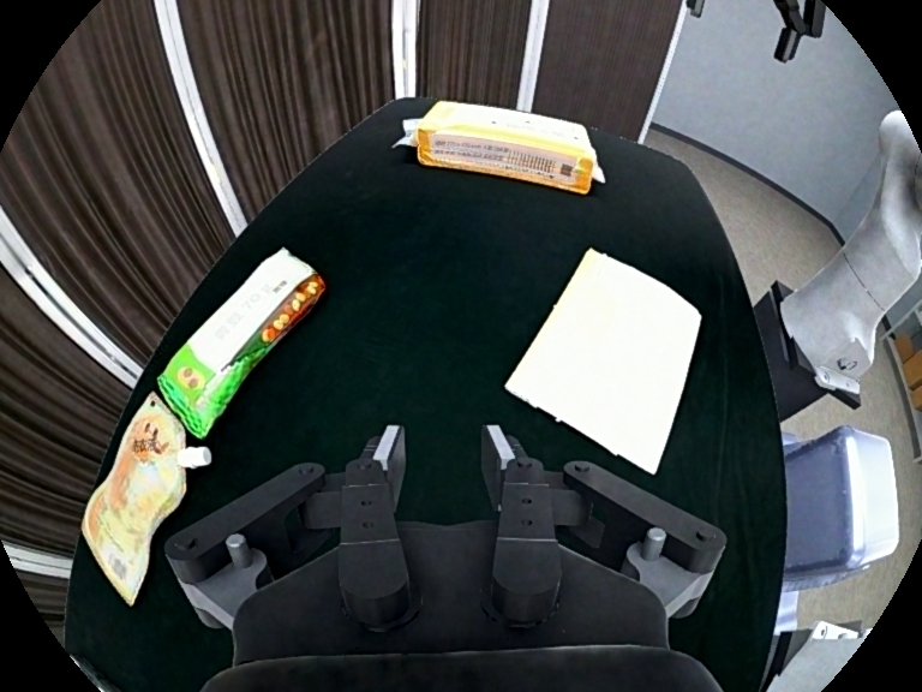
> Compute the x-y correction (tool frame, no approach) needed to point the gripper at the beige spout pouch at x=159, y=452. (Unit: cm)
left by 25.1 cm, down by 5.4 cm
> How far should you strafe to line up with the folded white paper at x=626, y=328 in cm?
right by 18.3 cm
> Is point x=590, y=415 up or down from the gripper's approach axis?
down
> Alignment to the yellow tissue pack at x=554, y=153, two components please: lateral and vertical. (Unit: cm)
right by 15.6 cm, up by 27.7 cm
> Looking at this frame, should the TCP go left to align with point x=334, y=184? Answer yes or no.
yes
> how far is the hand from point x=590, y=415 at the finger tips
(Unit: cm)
approx. 16.9 cm
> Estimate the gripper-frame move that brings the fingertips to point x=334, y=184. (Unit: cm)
left by 15.7 cm, up by 24.1 cm, forward by 34.0 cm
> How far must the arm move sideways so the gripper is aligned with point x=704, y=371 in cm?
right by 27.7 cm
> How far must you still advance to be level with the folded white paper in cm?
approx. 16.8 cm
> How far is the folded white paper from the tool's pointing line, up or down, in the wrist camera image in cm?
up by 4.1 cm
